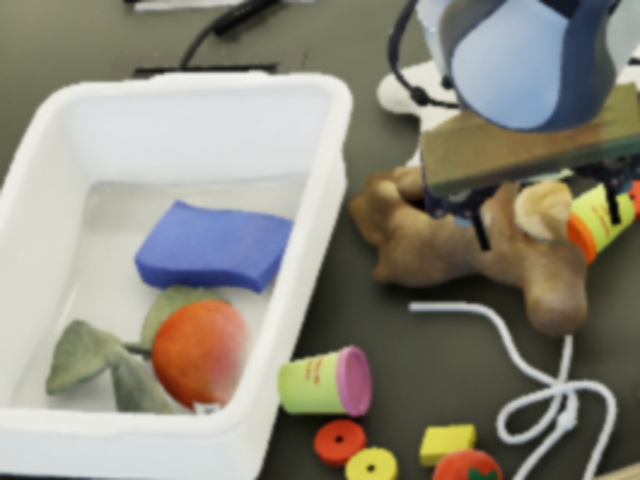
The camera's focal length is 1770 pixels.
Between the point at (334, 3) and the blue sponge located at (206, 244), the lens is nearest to the blue sponge located at (206, 244).
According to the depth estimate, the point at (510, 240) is 130cm from the camera.
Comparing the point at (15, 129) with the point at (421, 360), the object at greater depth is the point at (15, 129).
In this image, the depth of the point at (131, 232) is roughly 147cm.
